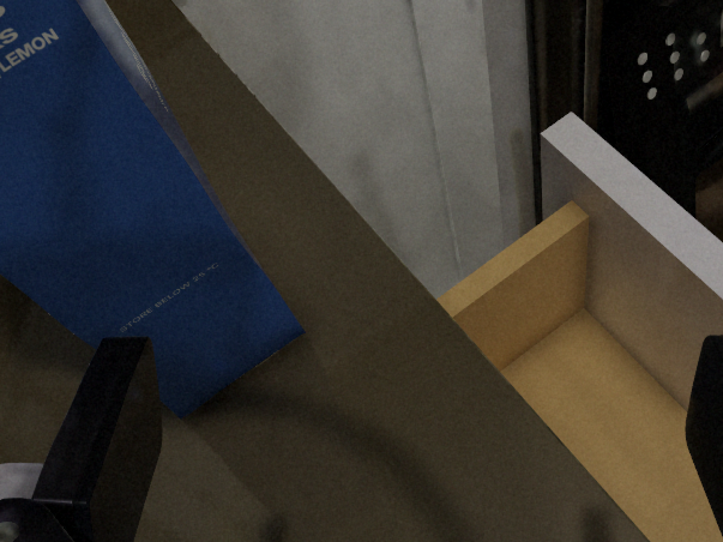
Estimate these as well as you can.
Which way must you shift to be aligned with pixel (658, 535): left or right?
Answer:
Right.
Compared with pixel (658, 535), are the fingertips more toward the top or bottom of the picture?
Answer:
Top.
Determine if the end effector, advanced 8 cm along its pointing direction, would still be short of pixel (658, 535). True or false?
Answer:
True.
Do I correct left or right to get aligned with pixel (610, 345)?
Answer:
Right.
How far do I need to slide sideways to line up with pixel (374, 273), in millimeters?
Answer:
Left 10 mm.
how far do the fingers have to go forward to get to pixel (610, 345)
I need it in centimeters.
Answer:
27.0 cm.
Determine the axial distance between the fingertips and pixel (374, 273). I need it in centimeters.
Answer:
16.2 cm.
